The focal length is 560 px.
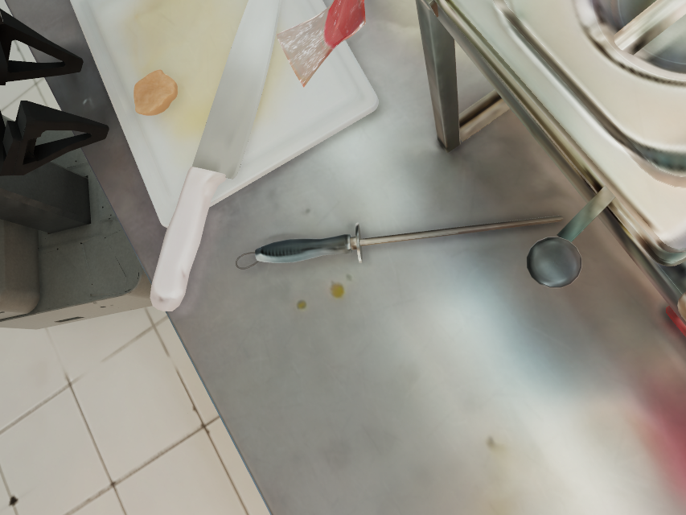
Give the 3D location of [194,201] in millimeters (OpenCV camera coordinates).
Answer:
(-144, -54, 533)

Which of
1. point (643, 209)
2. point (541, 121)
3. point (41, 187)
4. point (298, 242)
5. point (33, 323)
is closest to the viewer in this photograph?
point (643, 209)

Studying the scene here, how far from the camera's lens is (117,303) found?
52.63 inches

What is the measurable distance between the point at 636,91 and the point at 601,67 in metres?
0.018

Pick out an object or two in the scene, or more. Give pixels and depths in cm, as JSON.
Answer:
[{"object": "knife sharpening steel", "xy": [326, 246], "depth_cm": 50.3}, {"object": "white handled kitchen knife", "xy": [222, 142], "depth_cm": 54.8}, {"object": "flat tan chicken", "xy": [155, 89], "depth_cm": 56.8}]

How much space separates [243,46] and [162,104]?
0.333ft

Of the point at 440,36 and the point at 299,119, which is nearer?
the point at 440,36

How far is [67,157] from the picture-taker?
53.35 inches

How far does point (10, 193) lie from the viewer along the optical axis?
1.087m

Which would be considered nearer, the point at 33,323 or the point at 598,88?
the point at 598,88

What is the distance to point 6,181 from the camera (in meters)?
1.078

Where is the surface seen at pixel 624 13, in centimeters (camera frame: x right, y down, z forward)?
(12.7, -11.0, 25.4)

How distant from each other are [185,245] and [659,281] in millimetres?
403

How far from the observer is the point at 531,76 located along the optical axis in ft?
0.809

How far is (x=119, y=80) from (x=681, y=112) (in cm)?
54.6

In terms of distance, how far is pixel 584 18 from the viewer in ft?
0.807

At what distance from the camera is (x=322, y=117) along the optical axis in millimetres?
534

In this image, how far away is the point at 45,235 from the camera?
4.383ft
